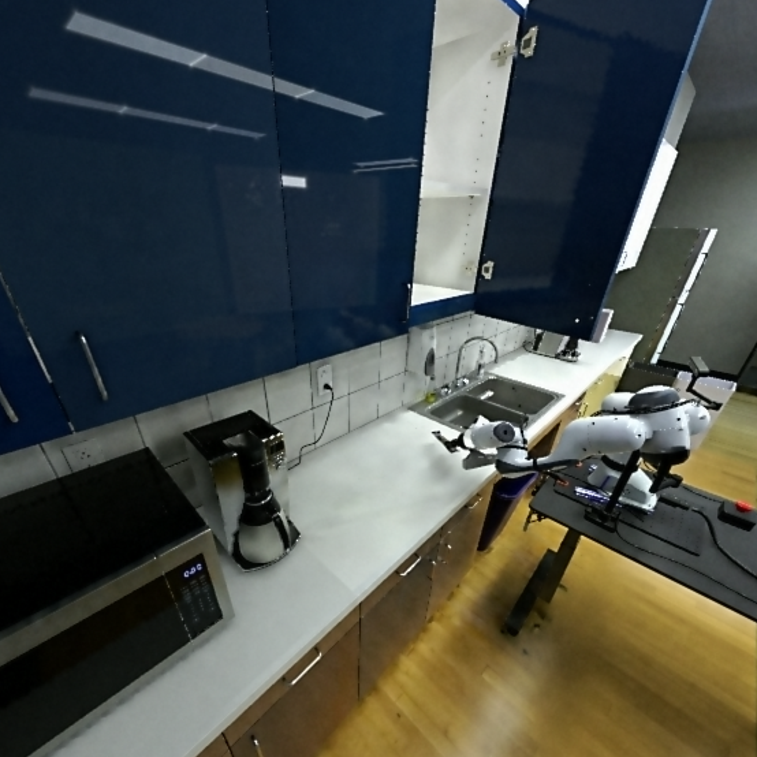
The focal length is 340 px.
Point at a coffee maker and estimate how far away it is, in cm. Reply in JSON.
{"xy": [260, 459], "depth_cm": 88.8}
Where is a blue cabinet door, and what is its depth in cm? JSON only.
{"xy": [578, 122], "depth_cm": 91.8}
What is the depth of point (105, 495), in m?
0.774
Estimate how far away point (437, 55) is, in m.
1.143
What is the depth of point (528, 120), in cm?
101.4
